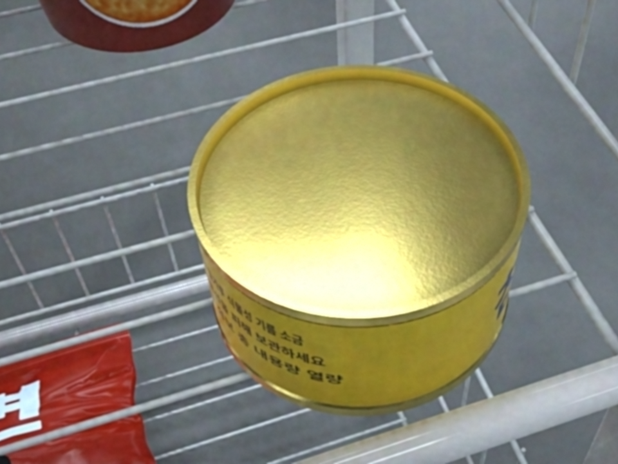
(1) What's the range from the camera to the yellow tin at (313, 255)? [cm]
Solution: Approximately 17.7 cm.
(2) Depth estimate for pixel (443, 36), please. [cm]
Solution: Pixel (443, 36) sits about 78.4 cm away.
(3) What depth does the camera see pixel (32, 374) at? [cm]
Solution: It's about 47.7 cm away.
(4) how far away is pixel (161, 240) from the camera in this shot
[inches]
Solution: 9.1 in.
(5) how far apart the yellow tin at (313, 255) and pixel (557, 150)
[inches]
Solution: Estimated: 21.8 in.
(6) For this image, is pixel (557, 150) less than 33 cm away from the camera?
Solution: No
